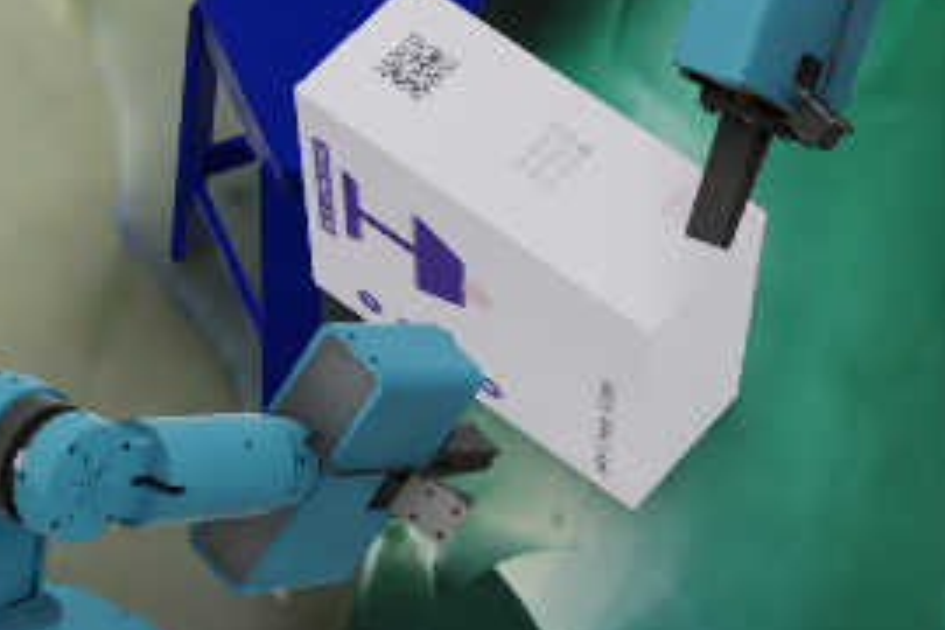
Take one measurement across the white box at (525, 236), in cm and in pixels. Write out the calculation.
Real span ≈ 34.0 cm
Edges: (304, 79), (737, 388)
Span in pixels = sqrt((737 - 304)^2 + (388 - 79)^2) = 532 px
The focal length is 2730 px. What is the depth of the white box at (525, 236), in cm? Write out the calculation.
Depth = focal length * real span / span in pixels = 2730 * 34.0 / 532 = 174.5 cm
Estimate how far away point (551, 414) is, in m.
1.732
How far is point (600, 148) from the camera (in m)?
1.625
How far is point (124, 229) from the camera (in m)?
2.728
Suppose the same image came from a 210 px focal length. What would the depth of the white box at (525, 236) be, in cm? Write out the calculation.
Depth = focal length * real span / span in pixels = 210 * 34.0 / 532 = 13.4 cm
